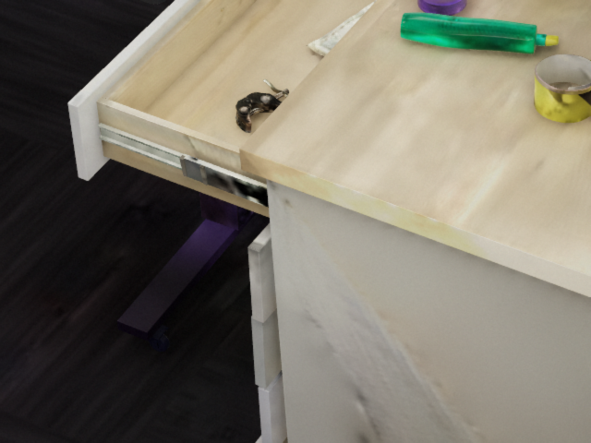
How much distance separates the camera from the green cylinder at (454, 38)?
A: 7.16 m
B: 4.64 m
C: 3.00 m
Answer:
C: 3.00 m
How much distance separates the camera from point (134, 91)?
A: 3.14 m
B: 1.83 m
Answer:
A: 3.14 m
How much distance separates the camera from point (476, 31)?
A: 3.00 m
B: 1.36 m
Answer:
A: 3.00 m
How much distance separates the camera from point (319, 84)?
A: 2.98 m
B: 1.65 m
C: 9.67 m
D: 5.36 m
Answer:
A: 2.98 m
